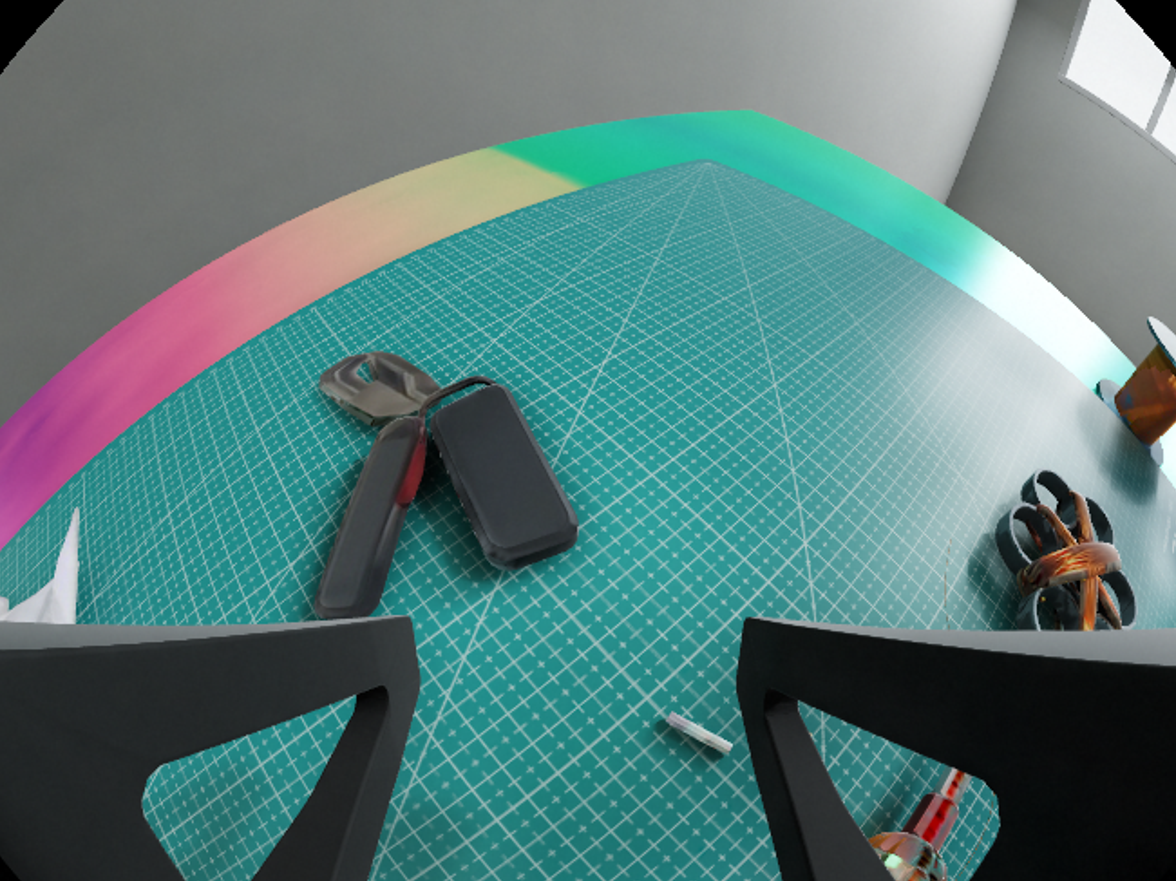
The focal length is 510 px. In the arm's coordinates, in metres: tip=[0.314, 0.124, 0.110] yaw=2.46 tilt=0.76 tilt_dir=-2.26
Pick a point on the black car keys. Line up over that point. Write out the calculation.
Black car keys: at (545, 523)
Where the gripper would land: (578, 700)
Offset right in the image ≈ -0.009 m
Offset up in the image ≈ 0.046 m
Image right, in the arm's axes = (cos(yaw), sin(yaw)) = (cos(2.46), sin(2.46)) = (-0.777, 0.630)
Image up, in the arm's axes = (-sin(yaw), cos(yaw)) = (-0.630, -0.777)
Move = offset right * image right + offset up * image up = -0.009 * (-0.777, 0.630) + 0.046 * (-0.630, -0.777) = (-0.022, -0.041) m
Goal = tip + move = (0.314, 0.124) + (-0.022, -0.041) = (0.292, 0.083) m
Length of the move = sqrt((-0.022)^2 + (-0.041)^2) = 0.047 m
Lined up before moving (within 0.02 m)? 0.047 >= 0.02, so no
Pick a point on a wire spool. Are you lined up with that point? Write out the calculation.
Wire spool: at (1142, 402)
Where the gripper would land: (578, 700)
Offset right in the image ≈ 0.347 m
Offset up in the image ≈ 0.128 m
Image right, in the arm's axes = (cos(yaw), sin(yaw)) = (cos(2.46), sin(2.46)) = (-0.777, 0.630)
Image up, in the arm's axes = (-sin(yaw), cos(yaw)) = (-0.630, -0.777)
Move = offset right * image right + offset up * image up = 0.347 * (-0.777, 0.630) + 0.128 * (-0.630, -0.777) = (-0.350, 0.119) m
Goal = tip + move = (0.314, 0.124) + (-0.350, 0.119) = (-0.036, 0.243) m
Length of the move = sqrt((-0.350)^2 + 0.119^2) = 0.370 m
Lined up (within 0.02 m)? 0.370 >= 0.02, so no
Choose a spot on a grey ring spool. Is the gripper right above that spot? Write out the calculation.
Grey ring spool: at (1093, 608)
Where the gripper would land: (578, 700)
Offset right in the image ≈ 0.180 m
Offset up in the image ≈ 0.008 m
Image right, in the arm's axes = (cos(yaw), sin(yaw)) = (cos(2.46), sin(2.46)) = (-0.777, 0.630)
Image up, in the arm's axes = (-sin(yaw), cos(yaw)) = (-0.630, -0.777)
Move = offset right * image right + offset up * image up = 0.180 * (-0.777, 0.630) + 0.008 * (-0.630, -0.777) = (-0.145, 0.107) m
Goal = tip + move = (0.314, 0.124) + (-0.145, 0.107) = (0.169, 0.231) m
Length of the move = sqrt((-0.145)^2 + 0.107^2) = 0.180 m
Lined up (within 0.02 m)? 0.180 >= 0.02, so no
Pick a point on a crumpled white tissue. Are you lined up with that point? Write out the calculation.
Crumpled white tissue: at (60, 612)
Where the gripper would land: (578, 700)
Offset right in the image ≈ -0.182 m
Offset up in the image ≈ 0.002 m
Image right, in the arm's axes = (cos(yaw), sin(yaw)) = (cos(2.46), sin(2.46)) = (-0.777, 0.630)
Image up, in the arm's axes = (-sin(yaw), cos(yaw)) = (-0.630, -0.777)
Move = offset right * image right + offset up * image up = -0.182 * (-0.777, 0.630) + 0.002 * (-0.630, -0.777) = (0.140, -0.116) m
Goal = tip + move = (0.314, 0.124) + (0.140, -0.116) = (0.454, 0.008) m
Length of the move = sqrt(0.140^2 + (-0.116)^2) = 0.182 m
Lined up (within 0.02 m)? 0.182 >= 0.02, so no
